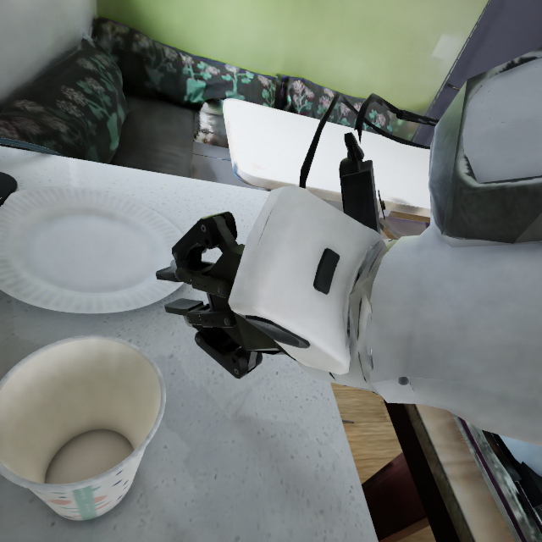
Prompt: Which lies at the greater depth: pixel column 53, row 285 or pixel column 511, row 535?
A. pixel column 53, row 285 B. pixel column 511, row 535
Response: B

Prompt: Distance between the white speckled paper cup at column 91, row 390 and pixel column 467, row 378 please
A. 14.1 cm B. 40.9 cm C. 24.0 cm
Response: C

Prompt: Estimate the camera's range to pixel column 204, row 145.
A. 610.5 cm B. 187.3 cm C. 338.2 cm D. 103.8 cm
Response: B

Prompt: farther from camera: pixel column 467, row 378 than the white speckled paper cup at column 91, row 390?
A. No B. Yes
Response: A

